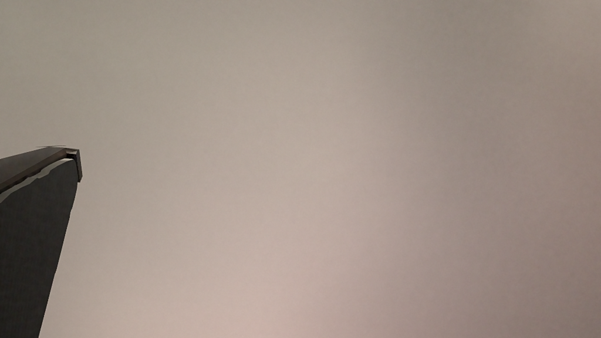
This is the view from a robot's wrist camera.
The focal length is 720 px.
[INFO] depth of the surface at (26, 252): 90 mm
[INFO] the surface at (46, 196) distance from lens: 96 mm
[INFO] the surface at (22, 260) depth from viewpoint: 89 mm
[INFO] distance from camera to the surface at (22, 236): 88 mm
[INFO] distance from camera to the surface at (2, 195): 83 mm
